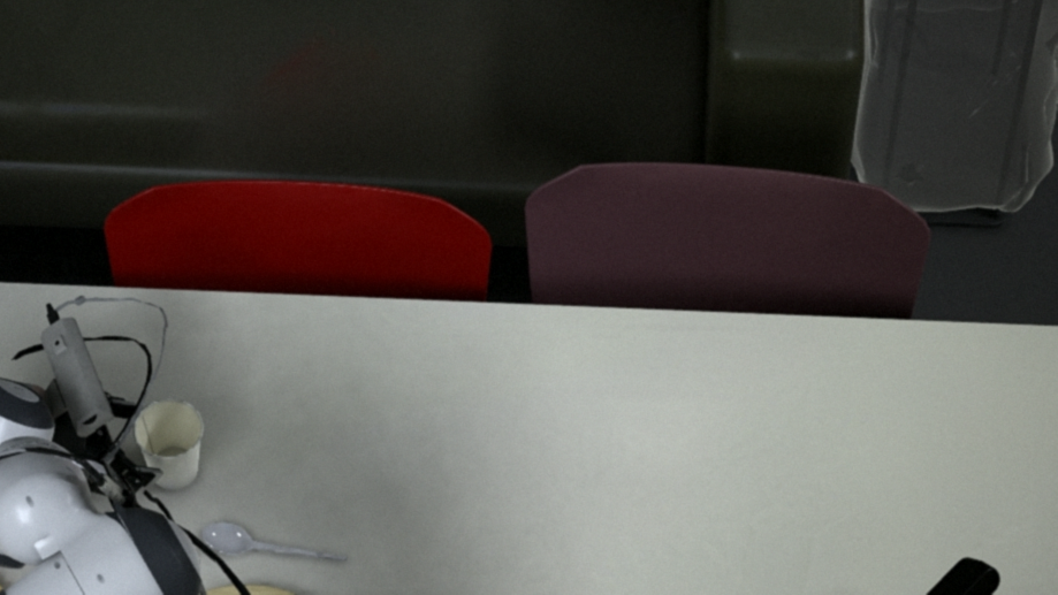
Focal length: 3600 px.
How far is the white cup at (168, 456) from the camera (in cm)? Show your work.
Physical span ≈ 10.6 cm
Edge pixels: (168, 398), (168, 488)
Apparent span = 488 − 398 = 90 px
Depth = focal length × physical span ÷ apparent span = 3600 × 10.6 ÷ 90 = 424.0 cm
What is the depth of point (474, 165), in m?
4.774
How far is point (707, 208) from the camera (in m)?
4.279
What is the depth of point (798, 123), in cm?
457.5
